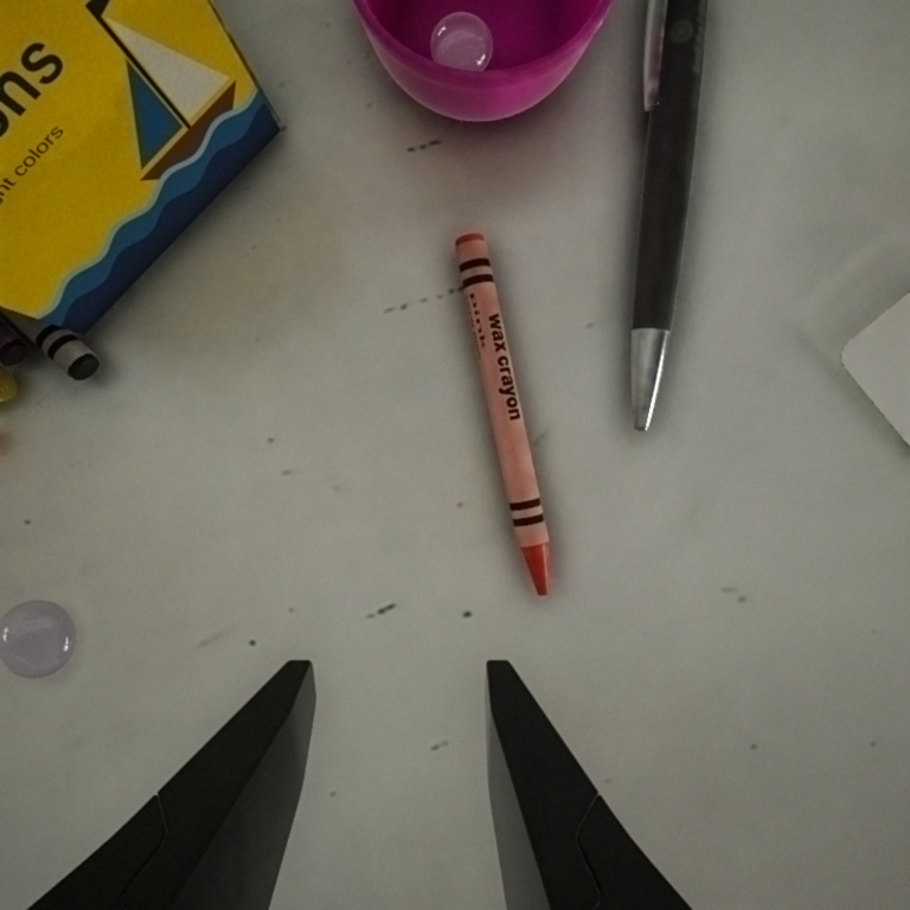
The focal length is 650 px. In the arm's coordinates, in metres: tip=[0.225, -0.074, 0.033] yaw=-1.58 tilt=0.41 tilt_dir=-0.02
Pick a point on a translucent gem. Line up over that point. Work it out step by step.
Translucent gem: pixel (36, 623)
Going straight down, the gripper lands at: (414, 614)
Offset right in the picture: about -0.092 m
Offset up in the picture: about 0.000 m
Picture right, in the arm's axes = (cos(yaw), sin(yaw)) = (cos(-1.58), sin(-1.58)) = (-0.009, -1.000)
Picture up, in the arm's axes = (-sin(yaw), cos(yaw)) = (1.000, -0.009)
Move = offset right * picture right + offset up * picture up = -0.092 * (-0.009, -1.000) + 0.000 * (1.000, -0.009) = (0.001, 0.092) m
Goal = tip + move = (0.225, -0.074) + (0.001, 0.092) = (0.226, 0.018) m
Length of the move = sqrt(0.001^2 + 0.092^2) = 0.092 m
Lined up to begin with (within 0.02 m)? 0.092 >= 0.02, so no
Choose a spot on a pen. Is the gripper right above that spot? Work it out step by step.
Pen: pixel (687, 37)
Going straight down, the gripper lands at: (414, 614)
Offset right in the picture: about 0.066 m
Offset up in the picture: about 0.143 m
Picture right, in the arm's axes = (cos(yaw), sin(yaw)) = (cos(-1.58), sin(-1.58)) = (-0.009, -1.000)
Picture up, in the arm's axes = (-sin(yaw), cos(yaw)) = (1.000, -0.009)
Move = offset right * picture right + offset up * picture up = 0.066 * (-0.009, -1.000) + 0.143 * (1.000, -0.009) = (0.142, -0.067) m
Goal = tip + move = (0.225, -0.074) + (0.142, -0.067) = (0.367, -0.141) m
Length of the move = sqrt(0.142^2 + (-0.067)^2) = 0.157 m
Lined up (within 0.02 m)? 0.157 >= 0.02, so no
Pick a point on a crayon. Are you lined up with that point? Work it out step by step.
Crayon: pixel (508, 397)
Going straight down, the gripper lands at: (414, 614)
Offset right in the picture: about 0.023 m
Offset up in the picture: about 0.055 m
Picture right, in the arm's axes = (cos(yaw), sin(yaw)) = (cos(-1.58), sin(-1.58)) = (-0.009, -1.000)
Picture up, in the arm's axes = (-sin(yaw), cos(yaw)) = (1.000, -0.009)
Move = offset right * picture right + offset up * picture up = 0.023 * (-0.009, -1.000) + 0.055 * (1.000, -0.009) = (0.055, -0.023) m
Goal = tip + move = (0.225, -0.074) + (0.055, -0.023) = (0.280, -0.097) m
Length of the move = sqrt(0.055^2 + (-0.023)^2) = 0.060 m
Lined up (within 0.02 m)? 0.060 >= 0.02, so no
